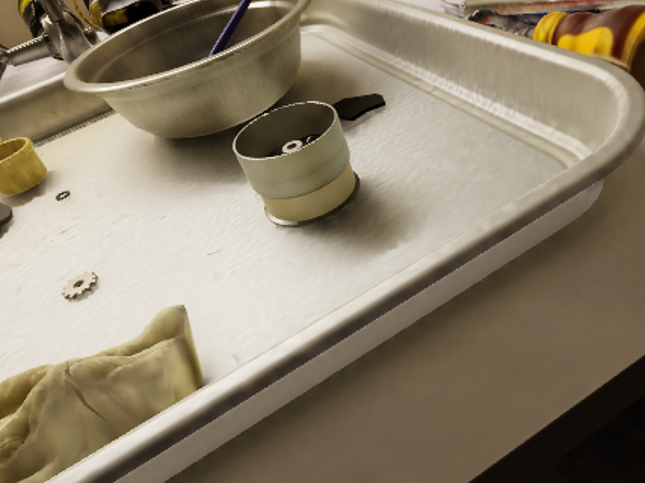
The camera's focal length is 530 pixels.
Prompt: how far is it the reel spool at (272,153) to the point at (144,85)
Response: 71 mm

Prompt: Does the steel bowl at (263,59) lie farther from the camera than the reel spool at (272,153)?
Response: yes

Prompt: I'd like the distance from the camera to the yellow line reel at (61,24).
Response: 440 mm

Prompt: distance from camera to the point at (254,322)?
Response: 173 mm

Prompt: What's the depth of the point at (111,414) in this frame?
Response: 136 mm

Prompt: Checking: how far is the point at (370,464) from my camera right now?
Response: 126 mm

